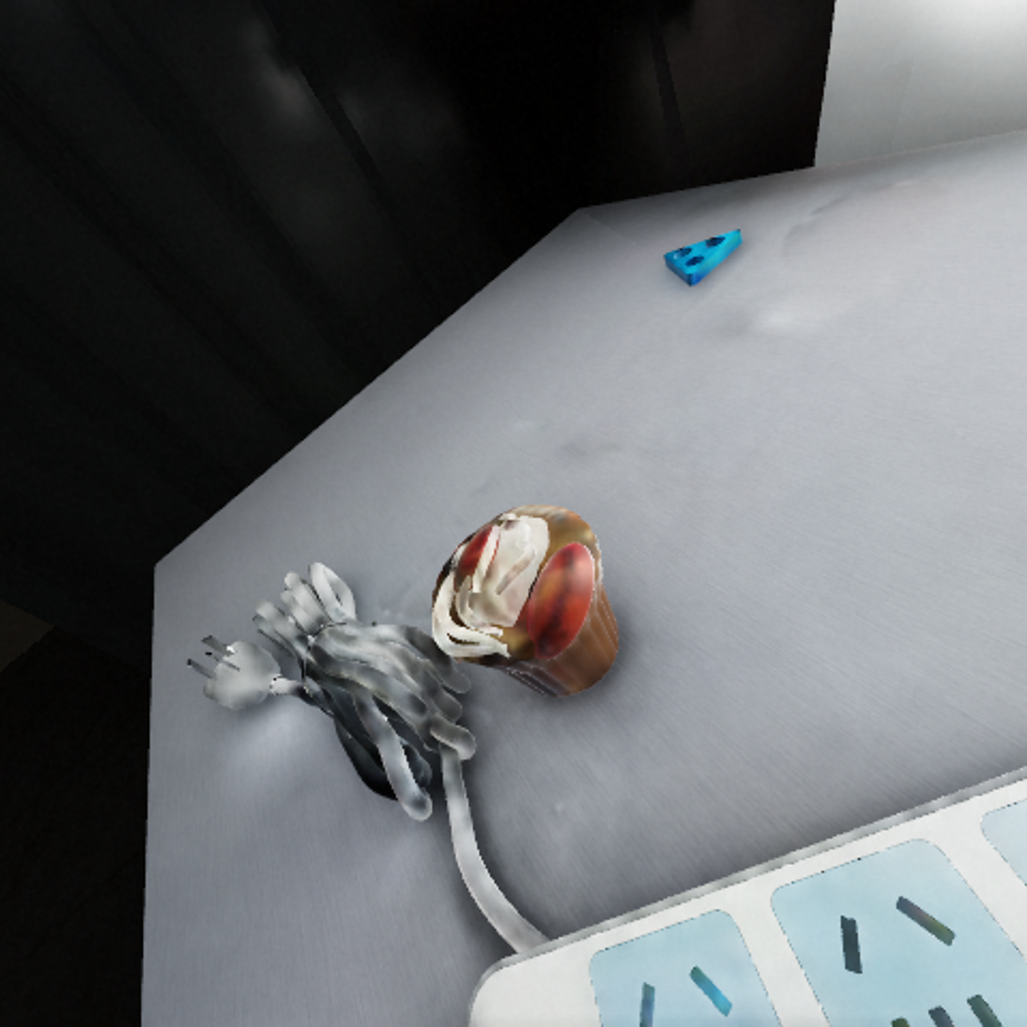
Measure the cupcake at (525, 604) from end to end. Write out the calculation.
Actual size ≈ 6.7 cm
Opposite edges: (525, 504), (525, 686)
Size in the image = 686 - 504 = 182 px
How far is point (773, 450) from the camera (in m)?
0.218
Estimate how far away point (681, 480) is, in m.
0.233
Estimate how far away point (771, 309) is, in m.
0.284
